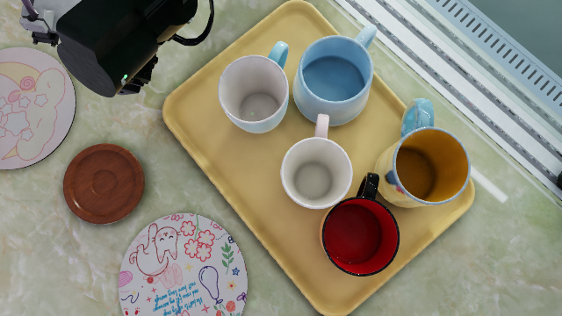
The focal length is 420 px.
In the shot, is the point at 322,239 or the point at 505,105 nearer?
the point at 322,239

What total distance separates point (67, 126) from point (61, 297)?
0.231m

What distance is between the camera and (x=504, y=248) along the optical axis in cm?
55.2

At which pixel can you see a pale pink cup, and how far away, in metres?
[312, 161], 0.562 metres

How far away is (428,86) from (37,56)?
56.0cm

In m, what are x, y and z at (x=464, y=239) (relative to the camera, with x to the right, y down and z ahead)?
(0.242, 0.107, 0.556)

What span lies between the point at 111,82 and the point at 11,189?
1.163 feet

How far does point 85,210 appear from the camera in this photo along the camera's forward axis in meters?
0.565

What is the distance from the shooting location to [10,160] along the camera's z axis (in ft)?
1.919

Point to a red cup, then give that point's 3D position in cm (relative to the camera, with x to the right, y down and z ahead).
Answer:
(349, 223), at (9.0, 8.6, 55.1)

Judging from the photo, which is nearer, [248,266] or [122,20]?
[122,20]

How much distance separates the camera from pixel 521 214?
0.558 m

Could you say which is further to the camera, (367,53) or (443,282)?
(443,282)

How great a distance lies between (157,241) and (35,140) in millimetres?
227

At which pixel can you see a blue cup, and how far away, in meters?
(330, 83), 0.580 meters

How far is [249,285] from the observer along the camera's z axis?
55.4cm

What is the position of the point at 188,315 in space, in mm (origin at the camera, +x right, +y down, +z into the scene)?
(-121, 206, 548)

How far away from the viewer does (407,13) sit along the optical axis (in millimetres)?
606

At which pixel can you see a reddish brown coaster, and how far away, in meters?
[97,179], 0.573 meters

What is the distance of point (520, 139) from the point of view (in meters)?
0.575

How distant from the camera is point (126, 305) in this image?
0.552 metres
